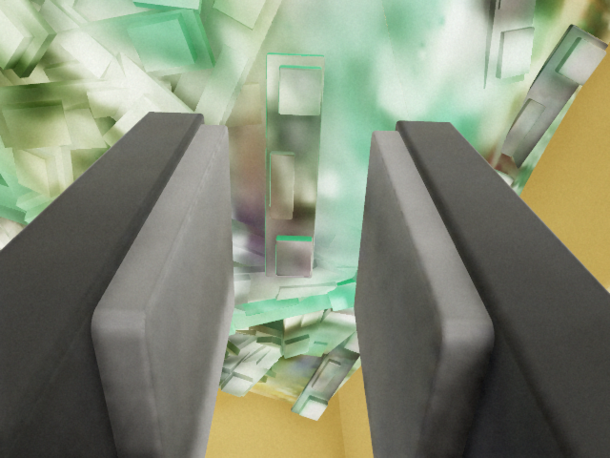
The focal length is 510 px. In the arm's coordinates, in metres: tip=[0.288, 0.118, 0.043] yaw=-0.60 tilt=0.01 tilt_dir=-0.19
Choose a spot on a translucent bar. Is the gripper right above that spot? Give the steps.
Translucent bar: at (301, 129)
Going straight down, the gripper lands at: (297, 167)
Gap right in the picture ~ 0.000 m
Gap up in the picture ~ 0.006 m
Picture right, in the arm's axes = (cos(yaw), sin(yaw)) = (cos(-0.60), sin(-0.60)) = (0.825, -0.565)
Picture up, in the arm's axes = (-sin(yaw), cos(yaw)) = (0.565, 0.825)
Move = gap right * picture right + gap up * picture up = 0.000 * (0.825, -0.565) + 0.006 * (0.565, 0.825) = (0.003, 0.005) m
New position = tip + move = (0.288, 0.118) + (0.003, 0.005) = (0.291, 0.123) m
Distance to move = sqrt(0.003**2 + 0.005**2) = 0.006 m
Lined up (within 0.02 m)? 0.006 < 0.02, so yes
